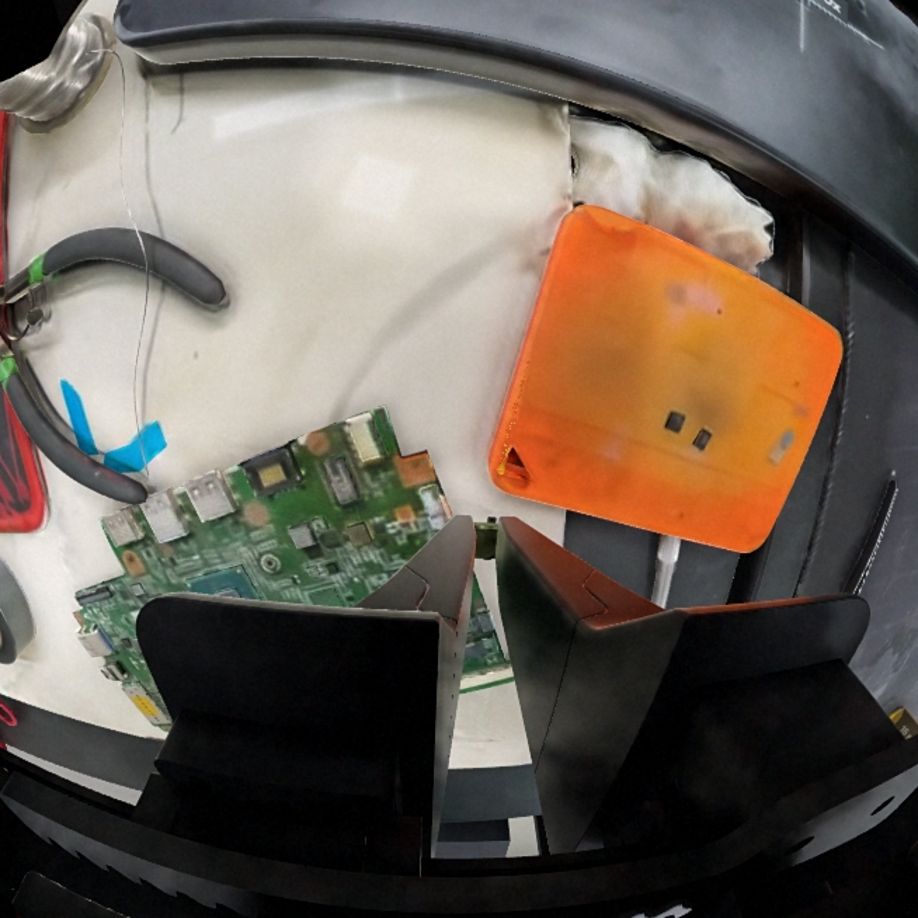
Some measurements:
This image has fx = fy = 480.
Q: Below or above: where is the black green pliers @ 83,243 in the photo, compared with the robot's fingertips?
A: above
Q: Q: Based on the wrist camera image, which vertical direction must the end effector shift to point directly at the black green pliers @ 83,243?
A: up
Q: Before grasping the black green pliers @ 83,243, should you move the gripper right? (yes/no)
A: no
